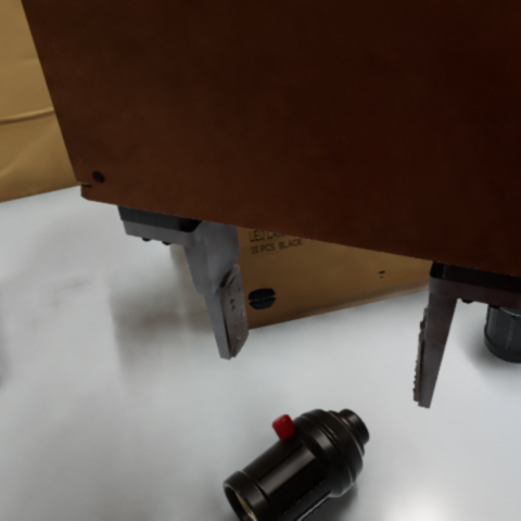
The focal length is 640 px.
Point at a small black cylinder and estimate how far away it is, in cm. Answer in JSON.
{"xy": [315, 467], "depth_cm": 27.4}
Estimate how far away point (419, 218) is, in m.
0.172
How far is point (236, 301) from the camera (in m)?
0.250
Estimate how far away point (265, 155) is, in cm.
17.6
